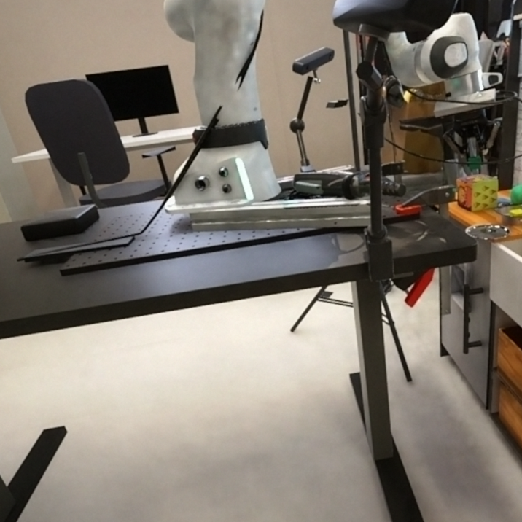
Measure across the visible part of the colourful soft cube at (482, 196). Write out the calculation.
Physical span ≈ 10.0 cm
Opposite edges: (478, 174), (485, 209)
Span in pixels = √((485 − 478)² + (209 − 174)²) = 36 px
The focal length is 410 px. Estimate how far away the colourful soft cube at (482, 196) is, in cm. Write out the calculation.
Depth = focal length × physical span ÷ span in pixels = 410 × 10.0 ÷ 36 = 113.9 cm
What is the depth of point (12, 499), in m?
1.074
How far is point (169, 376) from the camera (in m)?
1.552
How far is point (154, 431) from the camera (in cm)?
130.2
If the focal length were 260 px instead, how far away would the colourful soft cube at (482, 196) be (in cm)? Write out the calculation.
Depth = focal length × physical span ÷ span in pixels = 260 × 10.0 ÷ 36 = 72.2 cm
